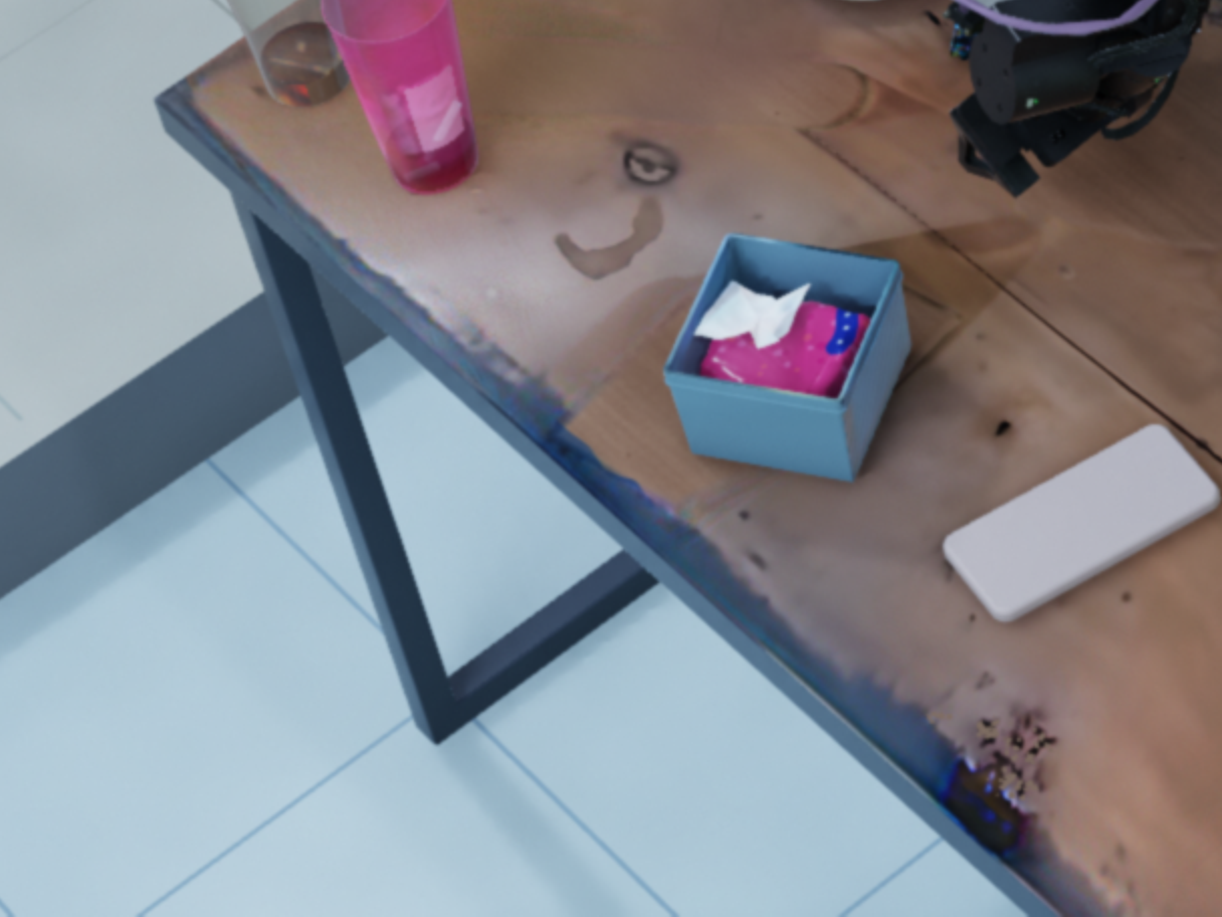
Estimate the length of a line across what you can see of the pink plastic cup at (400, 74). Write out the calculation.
True span ~ 7.5 cm
Edge pixels: (356, 94), (460, 49)
Apparent span = sqrt((460 - 356)**2 + (94 - 49)**2) = 113 px
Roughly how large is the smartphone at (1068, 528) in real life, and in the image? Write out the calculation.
True span ~ 16.2 cm
Edge pixels: (967, 584), (1193, 460)
Apparent span = sqrt((1193 - 967)**2 + (584 - 460)**2) = 258 px
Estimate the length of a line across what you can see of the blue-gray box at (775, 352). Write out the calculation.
True span ~ 14.7 cm
Edge pixels: (677, 335), (898, 375)
Apparent span = sqrt((898 - 677)**2 + (375 - 335)**2) = 225 px
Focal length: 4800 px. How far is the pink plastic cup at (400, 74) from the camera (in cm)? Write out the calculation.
Depth = focal length * true span / apparent span = 4800 * 7.5 / 113 = 318.6 cm
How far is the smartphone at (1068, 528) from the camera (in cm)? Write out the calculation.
Depth = focal length * true span / apparent span = 4800 * 16.2 / 258 = 301.4 cm
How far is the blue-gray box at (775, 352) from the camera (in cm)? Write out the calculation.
Depth = focal length * true span / apparent span = 4800 * 14.7 / 225 = 313.6 cm
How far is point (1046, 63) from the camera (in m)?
2.856
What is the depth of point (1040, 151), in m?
2.970
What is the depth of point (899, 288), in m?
3.005
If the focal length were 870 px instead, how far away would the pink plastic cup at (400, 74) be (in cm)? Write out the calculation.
Depth = focal length * true span / apparent span = 870 * 7.5 / 113 = 57.7 cm
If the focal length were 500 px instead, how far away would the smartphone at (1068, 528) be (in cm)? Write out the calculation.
Depth = focal length * true span / apparent span = 500 * 16.2 / 258 = 31.4 cm
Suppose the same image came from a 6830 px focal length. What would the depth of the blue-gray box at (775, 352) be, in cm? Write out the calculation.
Depth = focal length * true span / apparent span = 6830 * 14.7 / 225 = 446.2 cm
